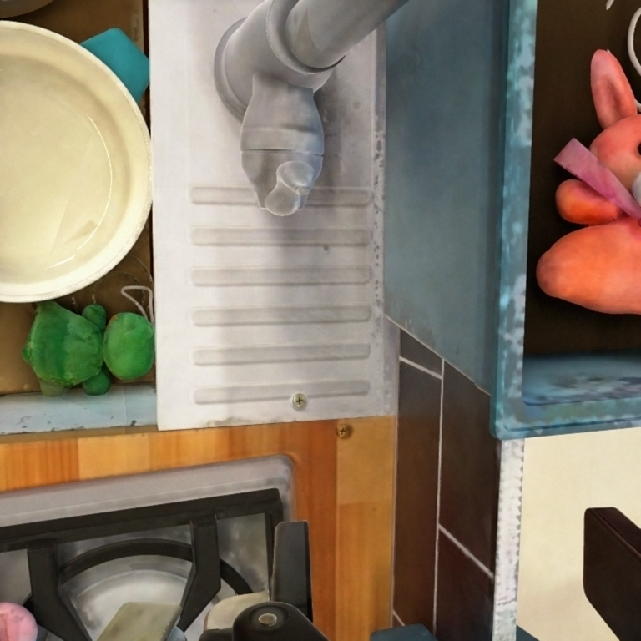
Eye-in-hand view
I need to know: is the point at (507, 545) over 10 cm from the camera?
yes
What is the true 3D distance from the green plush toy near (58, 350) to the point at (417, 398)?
about 18 cm
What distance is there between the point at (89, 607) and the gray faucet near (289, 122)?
about 22 cm
